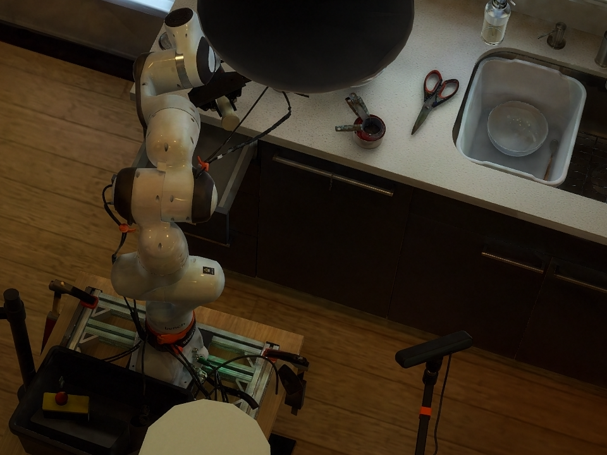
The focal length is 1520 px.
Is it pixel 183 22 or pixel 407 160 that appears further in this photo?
pixel 407 160

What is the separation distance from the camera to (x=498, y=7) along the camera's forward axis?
400.1 cm

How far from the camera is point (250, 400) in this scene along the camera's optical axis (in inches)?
142.08

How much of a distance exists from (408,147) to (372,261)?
507mm

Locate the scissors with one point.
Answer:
(422, 115)

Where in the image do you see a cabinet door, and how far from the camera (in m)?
[428,291], 4.378 m

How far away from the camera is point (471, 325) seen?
14.637 ft

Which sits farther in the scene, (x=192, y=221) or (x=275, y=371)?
(x=275, y=371)

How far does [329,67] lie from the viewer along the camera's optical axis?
7.027ft

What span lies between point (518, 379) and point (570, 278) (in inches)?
27.13

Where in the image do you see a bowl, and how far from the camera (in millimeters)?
(520, 136), 4230 millimeters

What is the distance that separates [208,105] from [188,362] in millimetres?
620

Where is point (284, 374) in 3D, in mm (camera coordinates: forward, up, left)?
(3693, -356, 47)

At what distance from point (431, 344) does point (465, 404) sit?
1405 mm

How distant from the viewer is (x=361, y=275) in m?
4.42

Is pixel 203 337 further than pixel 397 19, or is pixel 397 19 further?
pixel 203 337

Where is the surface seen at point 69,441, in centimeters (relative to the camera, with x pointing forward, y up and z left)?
(355.6, -49.8, 54.3)

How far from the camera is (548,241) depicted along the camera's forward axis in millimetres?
3958

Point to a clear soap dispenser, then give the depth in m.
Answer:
[499, 19], 4.020 m

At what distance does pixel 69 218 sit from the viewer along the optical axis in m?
4.84

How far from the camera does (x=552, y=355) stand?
4451mm

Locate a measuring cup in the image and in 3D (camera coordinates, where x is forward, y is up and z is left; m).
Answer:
(371, 122), at (3.921, 0.270, -0.175)
